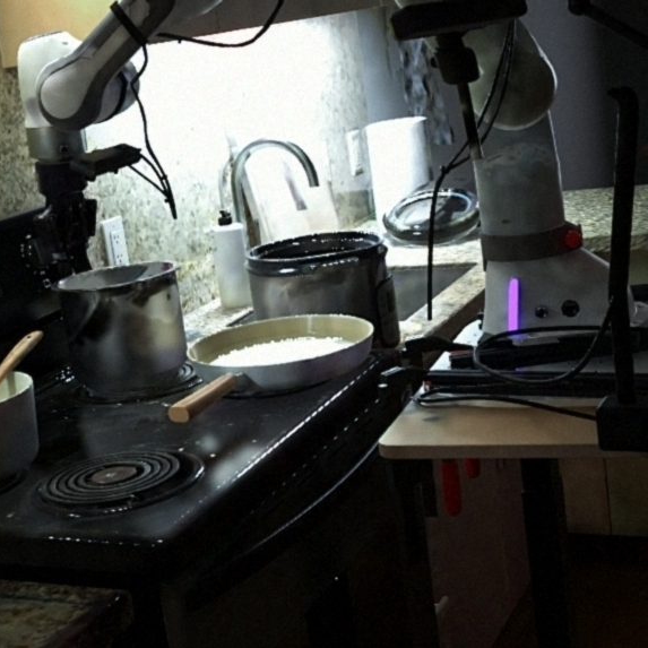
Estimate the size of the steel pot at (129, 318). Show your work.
Actual span ≈ 18.8 cm
Edges: (65, 336), (183, 317)
Span in pixels = √((183 − 65)² + (336 − 317)²) = 120 px
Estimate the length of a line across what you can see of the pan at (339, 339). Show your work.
Actual span ≈ 29.0 cm
Edges: (197, 377), (372, 326)
Span in pixels = √((372 − 197)² + (377 − 326)²) = 182 px
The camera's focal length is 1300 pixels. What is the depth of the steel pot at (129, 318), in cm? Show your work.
Depth = focal length × actual span ÷ span in pixels = 1300 × 18.8 ÷ 120 = 203.7 cm
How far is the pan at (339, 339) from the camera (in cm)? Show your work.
Depth = focal length × actual span ÷ span in pixels = 1300 × 29.0 ÷ 182 = 207.1 cm
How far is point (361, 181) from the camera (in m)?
3.709
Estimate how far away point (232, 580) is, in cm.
149.7
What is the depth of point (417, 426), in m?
1.602
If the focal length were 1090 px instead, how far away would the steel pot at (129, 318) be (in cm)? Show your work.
Depth = focal length × actual span ÷ span in pixels = 1090 × 18.8 ÷ 120 = 170.8 cm
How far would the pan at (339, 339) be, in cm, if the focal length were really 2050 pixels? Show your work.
Depth = focal length × actual span ÷ span in pixels = 2050 × 29.0 ÷ 182 = 326.6 cm
